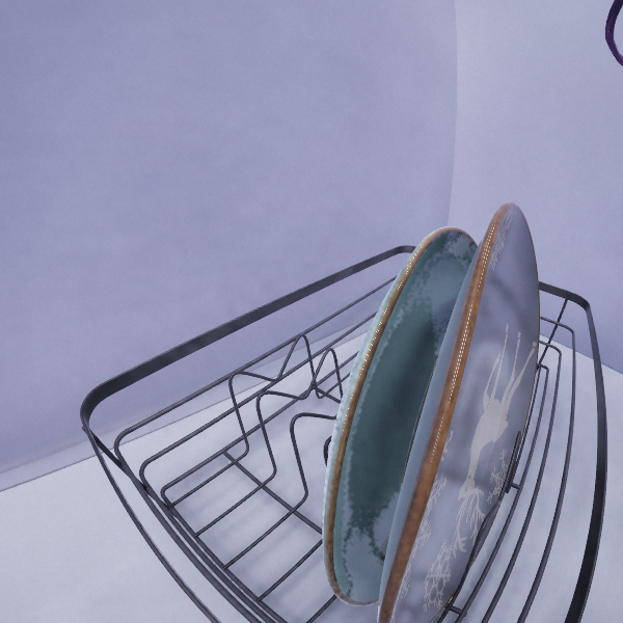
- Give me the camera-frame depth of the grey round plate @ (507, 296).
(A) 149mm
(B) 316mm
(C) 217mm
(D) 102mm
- (A) 149mm
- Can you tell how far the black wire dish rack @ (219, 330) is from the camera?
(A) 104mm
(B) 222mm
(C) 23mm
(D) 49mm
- (B) 222mm
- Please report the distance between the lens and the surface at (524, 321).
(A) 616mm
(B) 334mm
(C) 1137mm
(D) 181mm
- (D) 181mm
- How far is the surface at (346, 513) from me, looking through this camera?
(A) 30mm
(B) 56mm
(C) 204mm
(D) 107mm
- (D) 107mm
